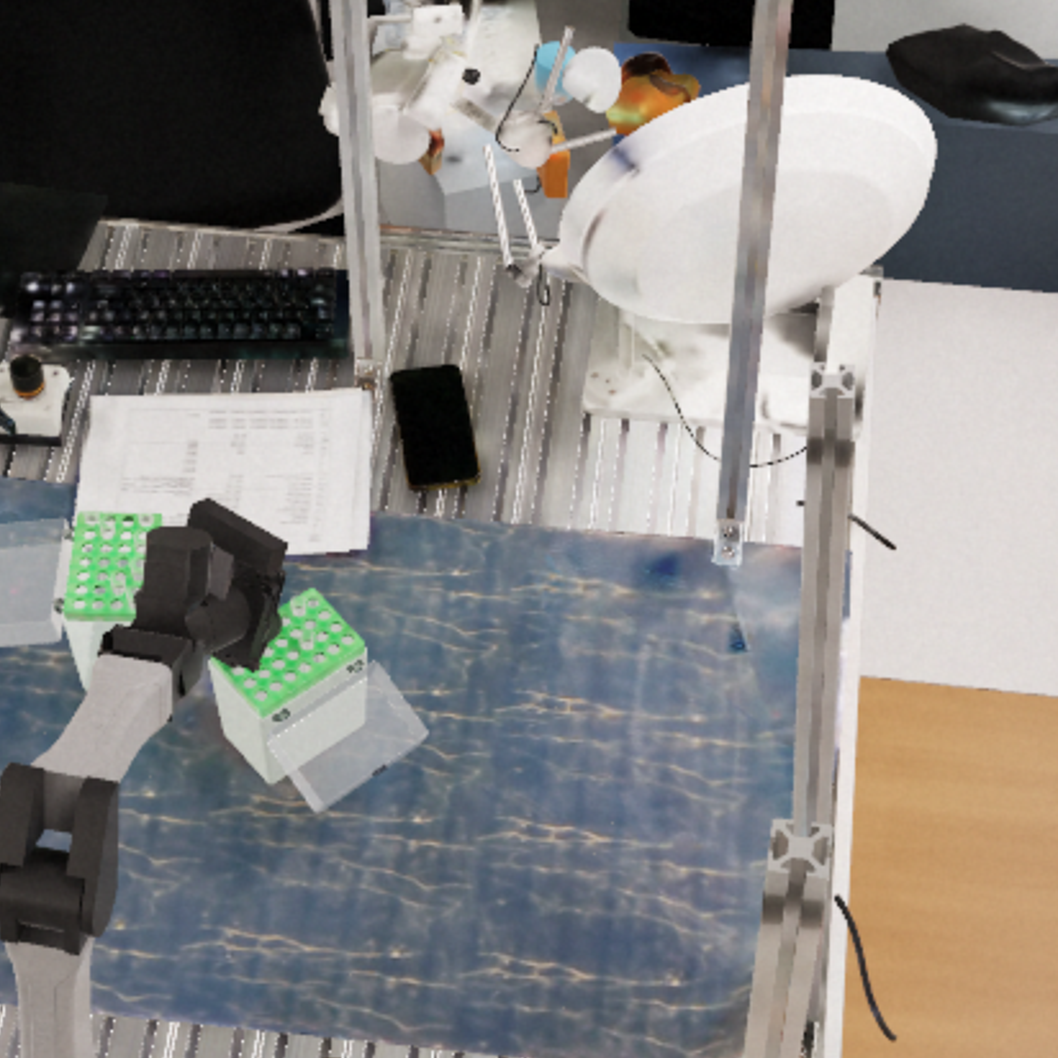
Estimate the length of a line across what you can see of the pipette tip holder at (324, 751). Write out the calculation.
Physical size: about 15.3 cm
Edge pixels: (243, 754), (366, 663)
Apparent size = sqrt((366 - 243)^2 + (754 - 663)^2) = 153 px
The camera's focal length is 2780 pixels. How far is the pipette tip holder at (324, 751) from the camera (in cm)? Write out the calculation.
Distance from the camera = focal length * physical size / apparent size = 2780 * 15.3 / 153 = 278.0 cm
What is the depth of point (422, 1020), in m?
2.511
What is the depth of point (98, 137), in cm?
353.4
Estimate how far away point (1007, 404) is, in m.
3.907
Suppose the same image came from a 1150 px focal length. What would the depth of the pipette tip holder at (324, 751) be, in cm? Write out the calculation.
Distance from the camera = focal length * physical size / apparent size = 1150 * 15.3 / 153 = 115.0 cm
